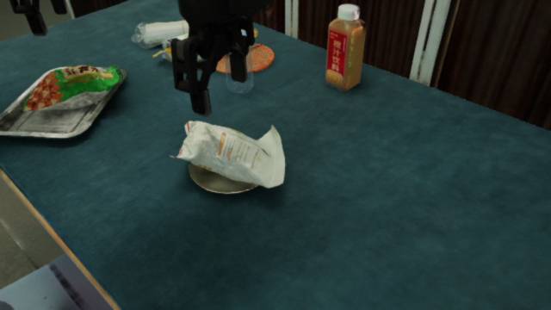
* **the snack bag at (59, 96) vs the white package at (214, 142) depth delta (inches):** 6.6
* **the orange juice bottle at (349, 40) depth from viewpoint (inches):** 31.2
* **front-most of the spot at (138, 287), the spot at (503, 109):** spot at (138, 287)
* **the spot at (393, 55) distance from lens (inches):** 37.9
